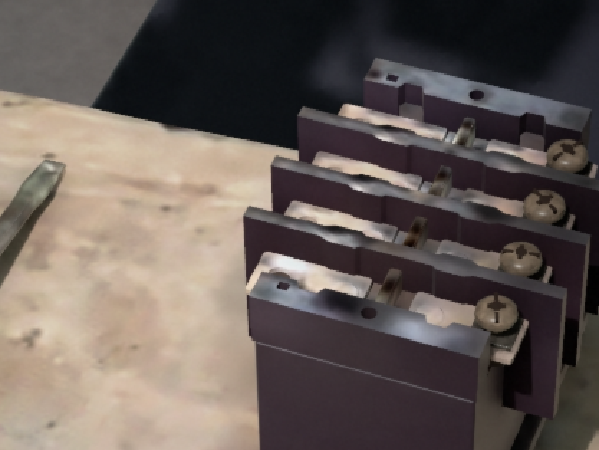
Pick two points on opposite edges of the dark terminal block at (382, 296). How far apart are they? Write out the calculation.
Actual size ≈ 7.7 cm
Edges: (244, 256), (580, 355)
Size in the image = √((580 - 244)² + (355 - 256)²) = 350 px
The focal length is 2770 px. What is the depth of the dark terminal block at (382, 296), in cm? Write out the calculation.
Distance from the camera = focal length × actual size / size in the image = 2770 × 7.7 / 350 = 60.9 cm
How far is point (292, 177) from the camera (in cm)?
60.0
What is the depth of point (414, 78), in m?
0.616
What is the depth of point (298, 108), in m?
1.079
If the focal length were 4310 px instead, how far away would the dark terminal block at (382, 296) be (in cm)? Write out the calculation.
Distance from the camera = focal length × actual size / size in the image = 4310 × 7.7 / 350 = 94.8 cm
